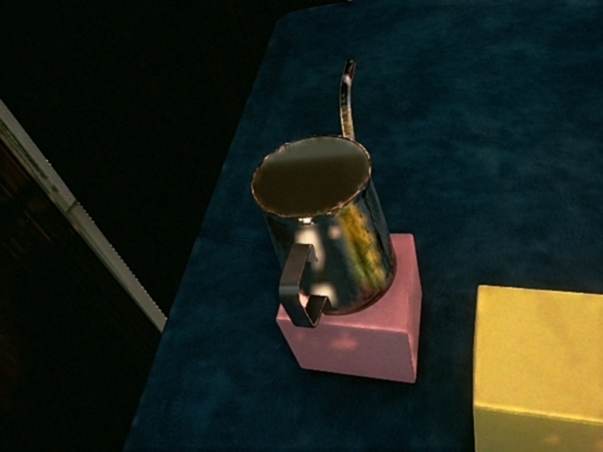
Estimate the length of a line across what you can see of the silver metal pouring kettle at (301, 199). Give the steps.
Real size ≈ 5.8 cm
Edges: (262, 208), (373, 184)
Apparent size = √((373 - 262)² + (208 - 184)²) = 114 px
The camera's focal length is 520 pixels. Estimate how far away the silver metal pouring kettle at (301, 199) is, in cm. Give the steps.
Depth = focal length · real size / apparent size = 520 · 5.8 / 114 = 26.5 cm
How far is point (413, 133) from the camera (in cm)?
50.0
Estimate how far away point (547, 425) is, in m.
0.237
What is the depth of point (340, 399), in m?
0.335
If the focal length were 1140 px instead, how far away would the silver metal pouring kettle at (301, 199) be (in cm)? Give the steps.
Depth = focal length · real size / apparent size = 1140 · 5.8 / 114 = 58.0 cm
